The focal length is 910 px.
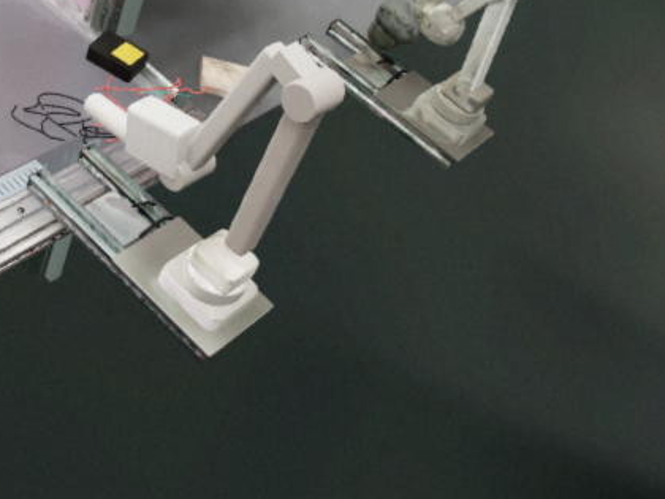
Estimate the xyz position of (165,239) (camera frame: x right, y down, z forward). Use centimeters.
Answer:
(-24.7, -1.5, 131.8)

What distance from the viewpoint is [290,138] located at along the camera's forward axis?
1.041 m

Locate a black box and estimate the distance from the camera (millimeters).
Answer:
(114, 62), 1523 millimeters

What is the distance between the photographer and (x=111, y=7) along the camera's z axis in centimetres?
155.5

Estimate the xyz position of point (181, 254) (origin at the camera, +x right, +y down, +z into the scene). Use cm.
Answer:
(-21.5, 0.6, 127.1)

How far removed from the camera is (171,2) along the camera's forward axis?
1.759m

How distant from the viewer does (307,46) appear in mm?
1786

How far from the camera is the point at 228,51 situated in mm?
1729

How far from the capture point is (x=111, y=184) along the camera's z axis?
4.523ft

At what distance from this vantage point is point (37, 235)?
1.286 m

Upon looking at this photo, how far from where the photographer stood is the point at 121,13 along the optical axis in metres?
1.590
